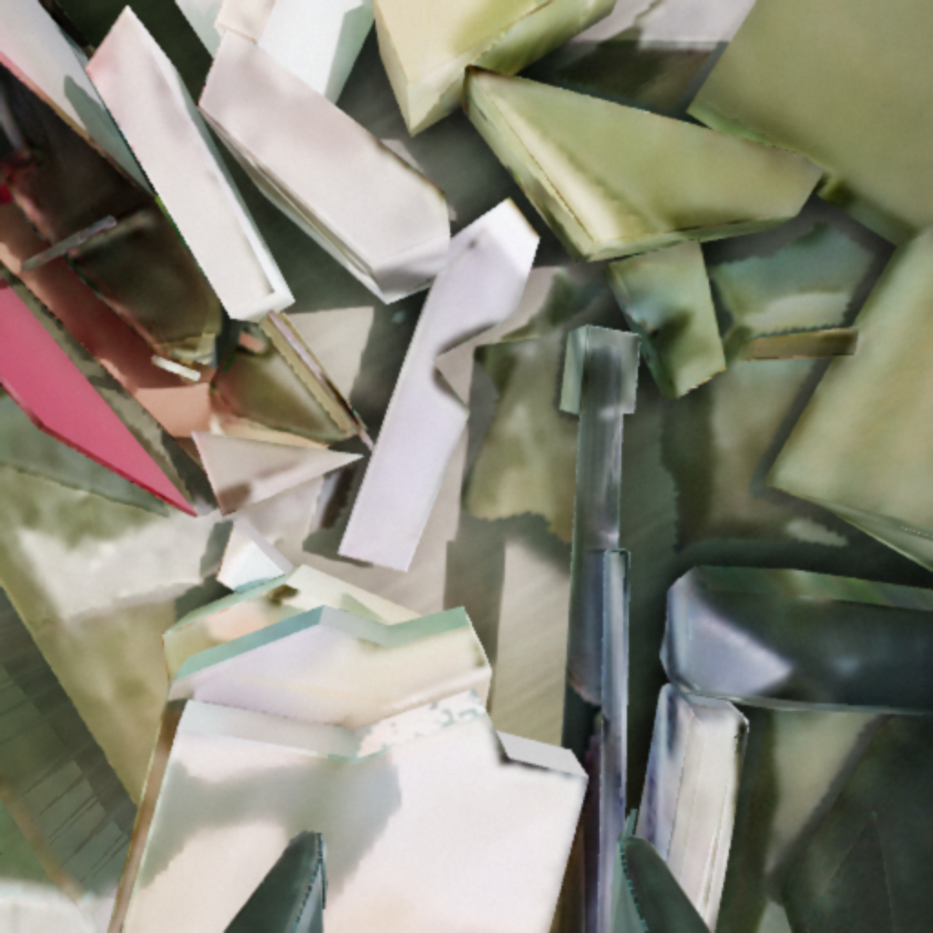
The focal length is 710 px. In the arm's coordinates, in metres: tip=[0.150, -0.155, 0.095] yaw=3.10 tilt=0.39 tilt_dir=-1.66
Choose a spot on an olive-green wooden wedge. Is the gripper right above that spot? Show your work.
Olive-green wooden wedge: pixel (647, 161)
Going straight down, the gripper lands at: (471, 747)
Offset right in the picture ~ 0.037 m
Offset up in the picture ~ 0.125 m
Picture right, in the arm's axes = (cos(yaw), sin(yaw)) = (cos(3.10), sin(3.10)) = (-0.999, 0.042)
Picture up, in the arm's axes = (-sin(yaw), cos(yaw)) = (-0.042, -0.999)
Move = offset right * picture right + offset up * picture up = 0.037 * (-0.999, 0.042) + 0.125 * (-0.042, -0.999) = (-0.042, -0.123) m
New position = tip + move = (0.150, -0.155) + (-0.042, -0.123) = (0.108, -0.278) m
Distance to move = sqrt((-0.042)**2 + (-0.123)**2) = 0.130 m
Lined up (within 0.02 m)? 0.130 >= 0.02, so no
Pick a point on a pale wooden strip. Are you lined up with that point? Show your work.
Pale wooden strip: pixel (481, 276)
Going straight down, the gripper lands at: (471, 747)
Offset right in the picture ~ -0.001 m
Offset up in the picture ~ 0.097 m
Picture right, in the arm's axes = (cos(yaw), sin(yaw)) = (cos(3.10), sin(3.10)) = (-0.999, 0.042)
Picture up, in the arm's axes = (-sin(yaw), cos(yaw)) = (-0.042, -0.999)
Move = offset right * picture right + offset up * picture up = -0.001 * (-0.999, 0.042) + 0.097 * (-0.042, -0.999) = (-0.003, -0.097) m
New position = tip + move = (0.150, -0.155) + (-0.003, -0.097) = (0.147, -0.252) m
Distance to move = sqrt((-0.003)**2 + (-0.097)**2) = 0.097 m
Lined up (within 0.02 m)? 0.097 >= 0.02, so no
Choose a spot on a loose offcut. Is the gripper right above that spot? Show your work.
Loose offcut: pixel (332, 155)
Going straight down, the gripper lands at: (471, 747)
Offset right in the picture ~ -0.031 m
Offset up in the picture ~ 0.109 m
Picture right, in the arm's axes = (cos(yaw), sin(yaw)) = (cos(3.10), sin(3.10)) = (-0.999, 0.042)
Picture up, in the arm's axes = (-sin(yaw), cos(yaw)) = (-0.042, -0.999)
Move = offset right * picture right + offset up * picture up = -0.031 * (-0.999, 0.042) + 0.109 * (-0.042, -0.999) = (0.026, -0.110) m
New position = tip + move = (0.150, -0.155) + (0.026, -0.110) = (0.176, -0.265) m
Distance to move = sqrt(0.026**2 + (-0.110)**2) = 0.113 m
Lined up (within 0.02 m)? 0.113 >= 0.02, so no
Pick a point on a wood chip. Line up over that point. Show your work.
Wood chip: pixel (680, 356)
Going straight down, the gripper lands at: (471, 747)
Offset right in the picture ~ 0.050 m
Offset up in the picture ~ 0.081 m
Picture right, in the arm's axes = (cos(yaw), sin(yaw)) = (cos(3.10), sin(3.10)) = (-0.999, 0.042)
Picture up, in the arm's axes = (-sin(yaw), cos(yaw)) = (-0.042, -0.999)
Move = offset right * picture right + offset up * picture up = 0.050 * (-0.999, 0.042) + 0.081 * (-0.042, -0.999) = (-0.053, -0.079) m
New position = tip + move = (0.150, -0.155) + (-0.053, -0.079) = (0.097, -0.234) m
Distance to move = sqrt((-0.053)**2 + (-0.079)**2) = 0.095 m
Already lined up (within 0.02 m)? 0.095 >= 0.02, so no
